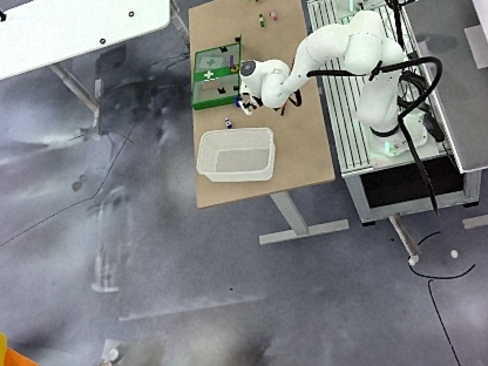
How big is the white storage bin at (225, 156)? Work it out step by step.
True size ≈ 33.0 cm
Edge pixels: (198, 154), (274, 154)
Size in the image = 274 − 198 = 76 px
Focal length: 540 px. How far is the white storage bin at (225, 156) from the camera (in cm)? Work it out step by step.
Depth = focal length × true size ÷ size in the image = 540 × 33.0 ÷ 76 = 234.5 cm
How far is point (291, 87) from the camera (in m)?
1.91
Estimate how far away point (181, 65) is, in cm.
397.7
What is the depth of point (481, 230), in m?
2.68
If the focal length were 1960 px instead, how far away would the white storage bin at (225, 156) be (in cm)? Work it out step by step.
Depth = focal length × true size ÷ size in the image = 1960 × 33.0 ÷ 76 = 851.1 cm
